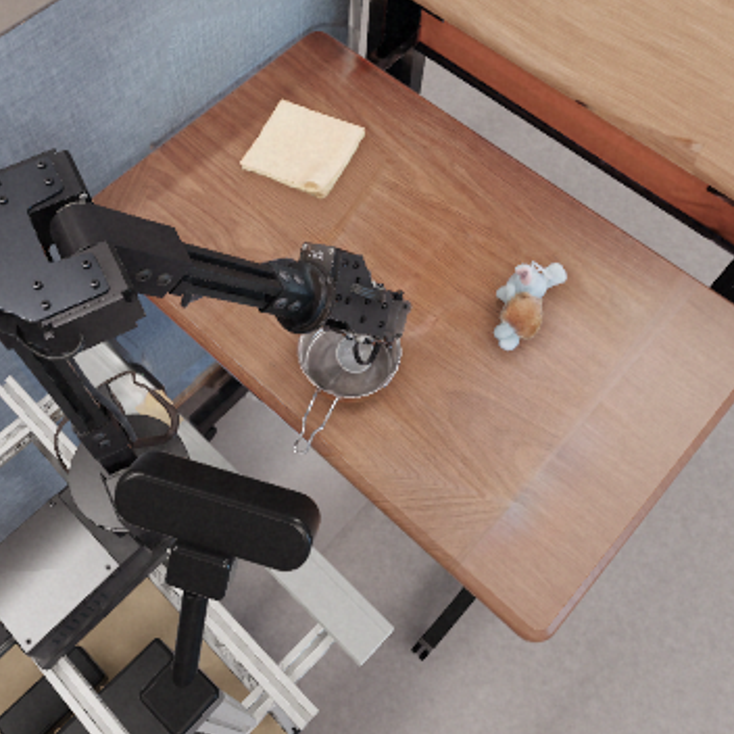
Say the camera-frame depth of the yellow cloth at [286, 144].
910 millimeters
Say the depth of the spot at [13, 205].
390 millimeters
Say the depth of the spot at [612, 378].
815 millimeters
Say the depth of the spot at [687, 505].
1426 millimeters
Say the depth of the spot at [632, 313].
847 millimeters
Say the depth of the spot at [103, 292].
370 millimeters
